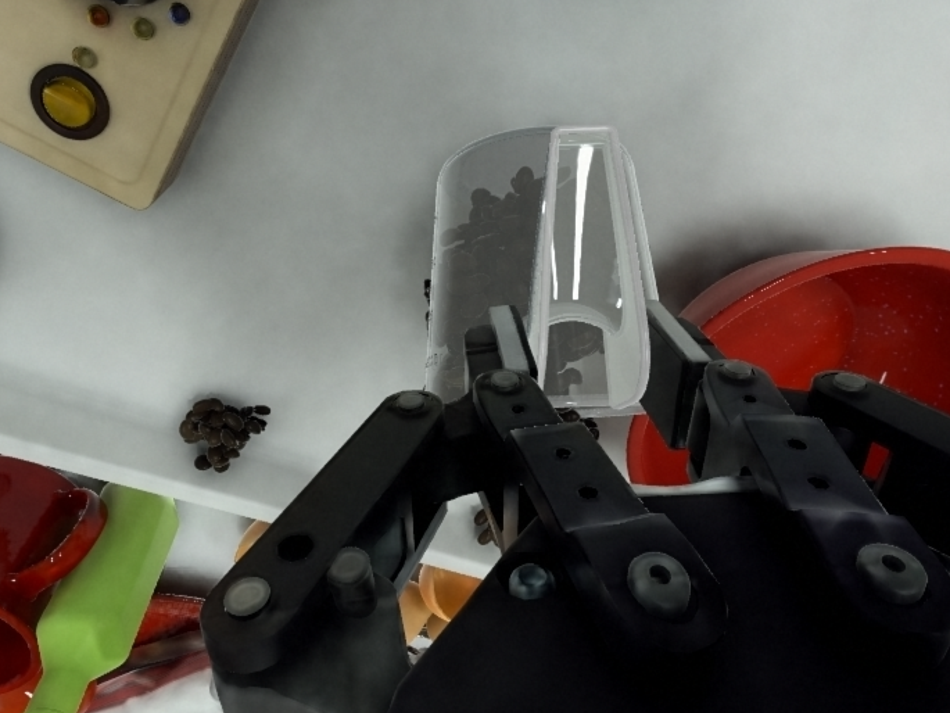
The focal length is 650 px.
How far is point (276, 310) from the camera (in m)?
0.288
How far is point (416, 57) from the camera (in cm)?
23.2
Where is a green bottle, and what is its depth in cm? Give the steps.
Position in the image: (70, 651)
Opposite edges: (50, 601), (135, 635)
Size in the image = sqrt((135 - 50)**2 + (635 - 601)**2) = 92 px
Real size ~ 4.2 cm
Distance = focal length * real size / size in the image = 650 * 4.2 / 92 = 29.7 cm
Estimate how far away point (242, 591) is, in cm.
7.8
